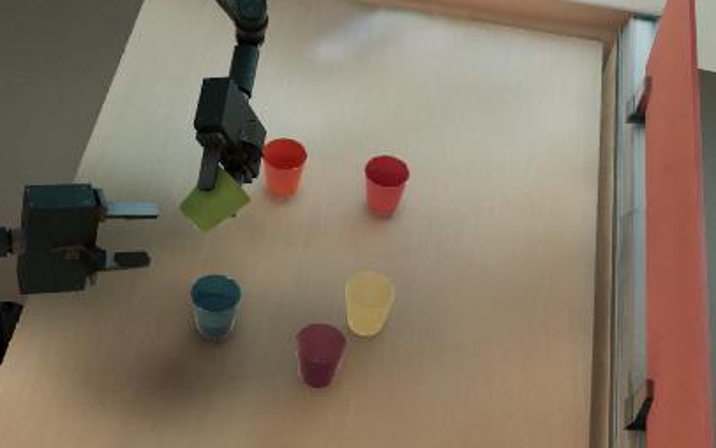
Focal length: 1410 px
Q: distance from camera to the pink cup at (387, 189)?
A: 236 cm
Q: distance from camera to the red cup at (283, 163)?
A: 245 cm
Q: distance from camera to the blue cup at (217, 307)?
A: 221 cm
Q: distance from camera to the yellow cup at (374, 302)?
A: 227 cm
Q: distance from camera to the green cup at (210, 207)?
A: 199 cm
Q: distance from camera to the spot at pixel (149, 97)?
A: 257 cm
